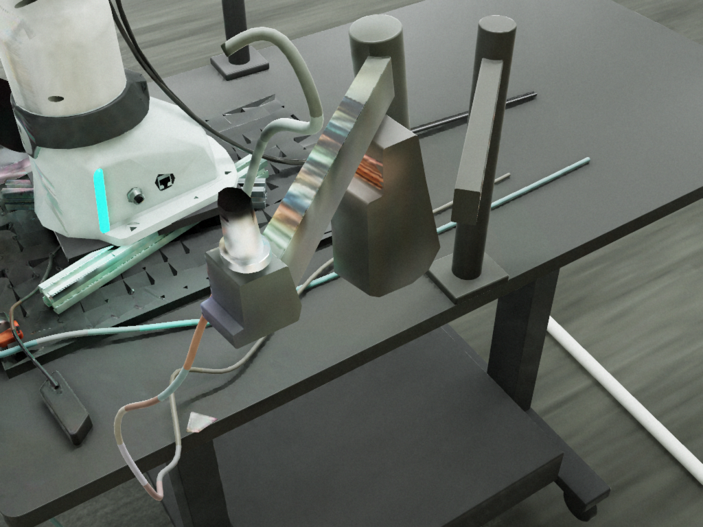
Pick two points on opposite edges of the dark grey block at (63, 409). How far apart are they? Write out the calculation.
Physical span ≈ 2.5 cm
Opposite edges: (54, 416), (78, 399)
Span in pixels = √((78 − 54)² + (416 − 399)²) = 29 px
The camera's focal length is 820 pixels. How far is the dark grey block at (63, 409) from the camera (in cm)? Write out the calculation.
Depth = focal length × physical span / span in pixels = 820 × 2.5 / 29 = 70.7 cm
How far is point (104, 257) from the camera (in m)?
0.850
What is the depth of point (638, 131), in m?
1.080
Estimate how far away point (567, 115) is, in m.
1.110
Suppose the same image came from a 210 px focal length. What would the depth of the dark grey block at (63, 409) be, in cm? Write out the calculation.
Depth = focal length × physical span / span in pixels = 210 × 2.5 / 29 = 18.1 cm
